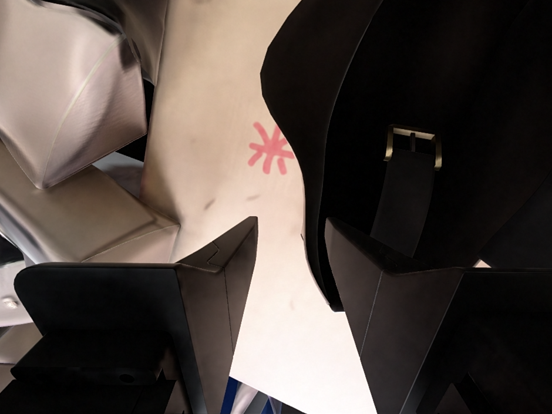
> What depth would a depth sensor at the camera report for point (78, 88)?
7.1 in
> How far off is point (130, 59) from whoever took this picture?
7.6 in
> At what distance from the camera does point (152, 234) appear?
11.0 in
